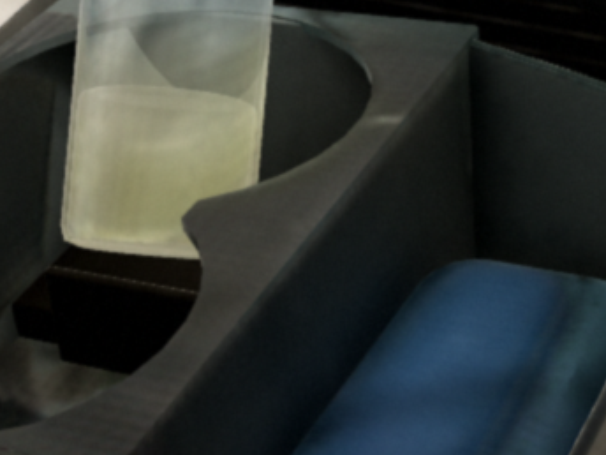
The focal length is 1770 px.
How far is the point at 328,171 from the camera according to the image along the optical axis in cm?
30.8

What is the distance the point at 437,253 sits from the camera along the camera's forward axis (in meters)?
0.352

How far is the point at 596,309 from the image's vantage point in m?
0.319

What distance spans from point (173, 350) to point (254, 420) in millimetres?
24

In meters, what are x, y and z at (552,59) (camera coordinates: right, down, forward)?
(0.054, -0.037, 0.393)

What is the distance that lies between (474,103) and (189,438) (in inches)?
4.78

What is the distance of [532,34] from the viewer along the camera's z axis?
1.329 feet

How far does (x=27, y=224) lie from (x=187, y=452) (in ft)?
0.420

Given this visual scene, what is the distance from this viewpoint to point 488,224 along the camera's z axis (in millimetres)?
370

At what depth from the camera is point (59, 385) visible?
358mm

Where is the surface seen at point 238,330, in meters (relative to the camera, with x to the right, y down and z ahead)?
(-0.010, 0.016, 0.271)

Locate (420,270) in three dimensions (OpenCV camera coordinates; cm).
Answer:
(2.3, 0.8, 34.4)

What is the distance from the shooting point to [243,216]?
0.977 ft

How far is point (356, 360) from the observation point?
320 mm

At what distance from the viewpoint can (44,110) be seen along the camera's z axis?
1.247 feet

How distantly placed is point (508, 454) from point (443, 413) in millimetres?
15

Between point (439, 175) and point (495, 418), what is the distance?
6.7 centimetres
